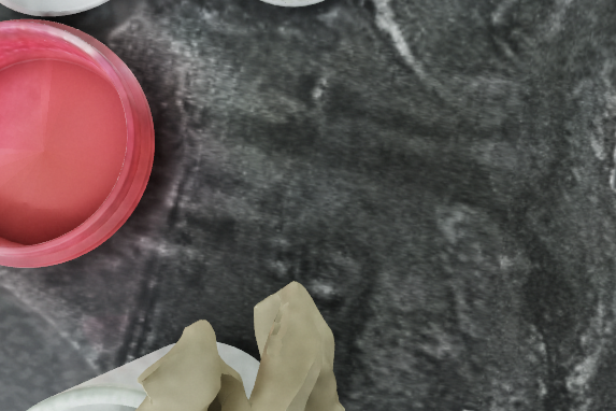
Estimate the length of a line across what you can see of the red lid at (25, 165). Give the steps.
Real size: about 9.4 cm
Edges: (25, 19), (25, 267)
Size in pixels = 267 - 19 = 248 px
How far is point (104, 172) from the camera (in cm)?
22.0
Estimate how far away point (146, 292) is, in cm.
22.5
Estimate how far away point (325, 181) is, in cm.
22.7
